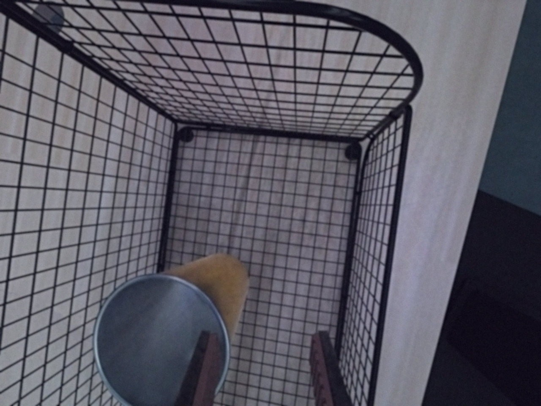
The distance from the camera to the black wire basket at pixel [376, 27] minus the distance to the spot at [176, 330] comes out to -0.114 m.
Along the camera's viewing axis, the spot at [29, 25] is 0.113 m out.
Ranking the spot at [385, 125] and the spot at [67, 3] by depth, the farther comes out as the spot at [385, 125].
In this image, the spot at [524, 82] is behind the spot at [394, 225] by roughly 0.668 m.
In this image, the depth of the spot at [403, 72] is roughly 0.104 m.
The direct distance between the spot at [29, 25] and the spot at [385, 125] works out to 0.214 m.
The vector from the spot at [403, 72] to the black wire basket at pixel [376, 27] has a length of 0.033 m.
